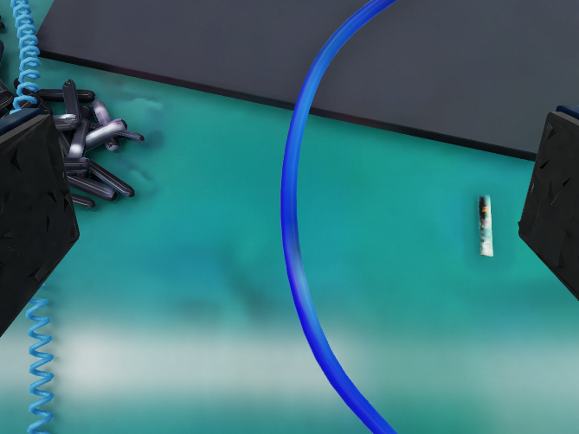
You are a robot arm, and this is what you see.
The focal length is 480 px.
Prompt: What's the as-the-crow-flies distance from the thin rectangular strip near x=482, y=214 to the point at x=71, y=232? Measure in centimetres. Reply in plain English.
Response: The distance of the thin rectangular strip near x=482, y=214 from the point at x=71, y=232 is about 15.8 cm.

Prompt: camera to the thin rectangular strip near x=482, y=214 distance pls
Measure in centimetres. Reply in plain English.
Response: The camera sees the thin rectangular strip near x=482, y=214 at a depth of 19.5 cm.

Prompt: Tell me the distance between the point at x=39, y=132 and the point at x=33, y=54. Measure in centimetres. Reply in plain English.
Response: The vector from the point at x=39, y=132 to the point at x=33, y=54 has a length of 17.1 cm.

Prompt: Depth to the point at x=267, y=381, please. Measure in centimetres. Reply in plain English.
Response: The distance from the camera to the point at x=267, y=381 is 17.7 cm.

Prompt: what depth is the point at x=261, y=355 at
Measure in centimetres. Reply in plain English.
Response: Relative to the camera, the point at x=261, y=355 sits at a depth of 18.1 cm.

